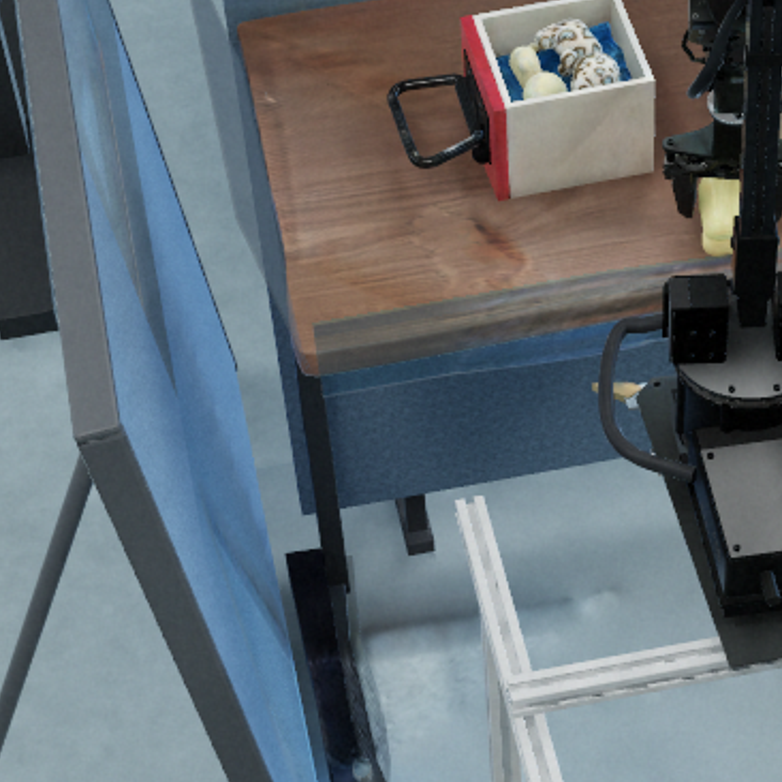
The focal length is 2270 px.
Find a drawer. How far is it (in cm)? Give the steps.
Position in the image: (515, 154)
Endpoints: (395, 125), (653, 76)
Size in pixels = √((653 − 395)² + (125 − 76)²) = 263 px
True size ≈ 19.9 cm
Depth = focal length × true size / size in pixels = 2270 × 19.9 / 263 = 171.8 cm
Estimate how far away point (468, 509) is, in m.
1.550
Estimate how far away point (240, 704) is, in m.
1.744
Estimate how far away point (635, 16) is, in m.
1.842
